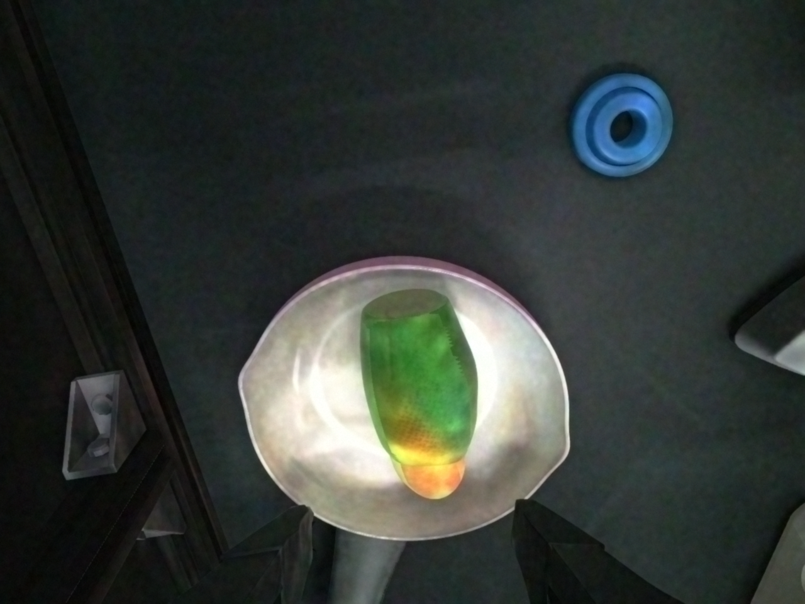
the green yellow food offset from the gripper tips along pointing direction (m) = 0.052
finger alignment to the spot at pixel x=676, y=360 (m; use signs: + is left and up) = -0.108, +0.015
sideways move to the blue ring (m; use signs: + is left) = -0.063
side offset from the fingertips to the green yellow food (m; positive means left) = -0.011
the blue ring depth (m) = 0.198
